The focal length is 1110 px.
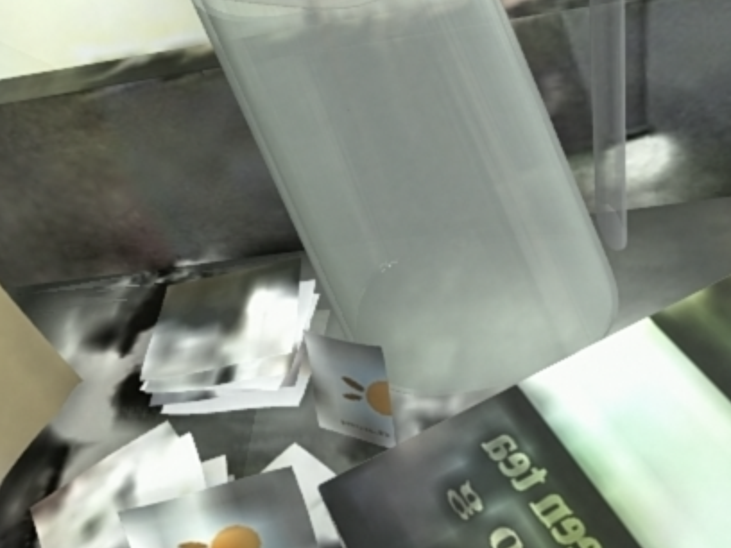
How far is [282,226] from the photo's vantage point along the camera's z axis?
479mm

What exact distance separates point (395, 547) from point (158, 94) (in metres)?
0.24

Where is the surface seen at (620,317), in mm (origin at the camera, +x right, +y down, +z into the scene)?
(94, 16, 414)

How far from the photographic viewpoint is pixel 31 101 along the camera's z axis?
17.46 inches

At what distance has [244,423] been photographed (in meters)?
0.42

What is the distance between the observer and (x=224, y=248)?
490mm

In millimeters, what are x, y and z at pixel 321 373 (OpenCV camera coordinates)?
(-15, 34, 392)

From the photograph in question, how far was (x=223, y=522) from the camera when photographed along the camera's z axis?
34.1 cm

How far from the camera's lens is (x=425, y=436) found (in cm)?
28.3

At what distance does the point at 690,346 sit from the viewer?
0.929 feet

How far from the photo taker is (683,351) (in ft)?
0.93

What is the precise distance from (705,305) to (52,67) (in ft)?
0.95

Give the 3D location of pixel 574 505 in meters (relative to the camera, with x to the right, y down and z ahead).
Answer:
(0.047, 0.052, 0.259)

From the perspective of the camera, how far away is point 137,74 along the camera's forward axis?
0.44 metres
